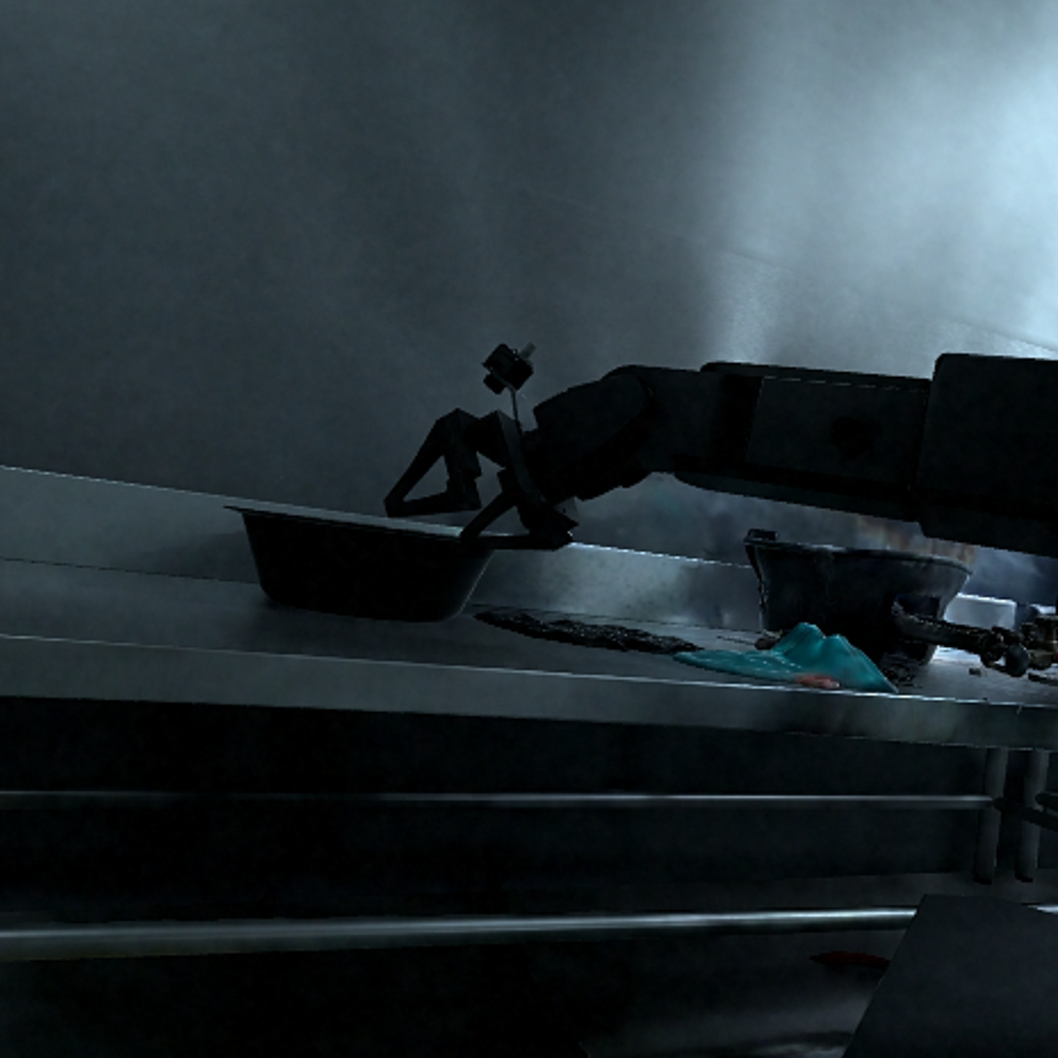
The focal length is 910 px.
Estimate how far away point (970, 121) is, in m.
1.833
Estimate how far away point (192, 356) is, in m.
1.245
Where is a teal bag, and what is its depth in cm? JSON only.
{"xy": [817, 664], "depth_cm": 97.3}
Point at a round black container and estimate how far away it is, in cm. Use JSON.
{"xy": [432, 578], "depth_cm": 102.4}
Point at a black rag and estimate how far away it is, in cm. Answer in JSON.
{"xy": [589, 635], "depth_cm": 107.8}
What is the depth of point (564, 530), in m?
0.689
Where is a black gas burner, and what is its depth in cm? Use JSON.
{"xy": [822, 582], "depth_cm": 133.9}
